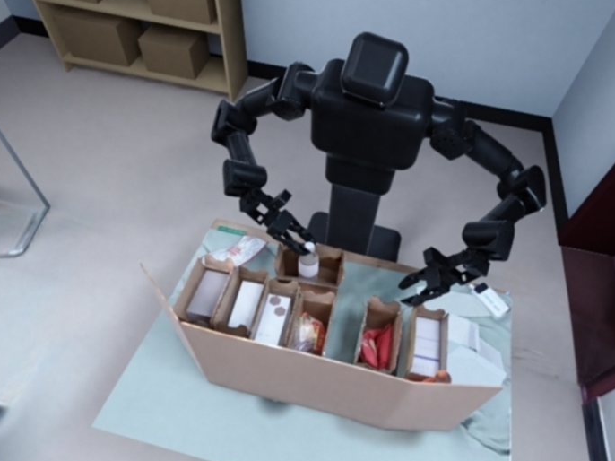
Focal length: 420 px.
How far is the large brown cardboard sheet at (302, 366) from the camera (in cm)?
112.3
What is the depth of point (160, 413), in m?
1.257
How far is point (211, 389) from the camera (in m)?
1.309
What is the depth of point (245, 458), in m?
1.205
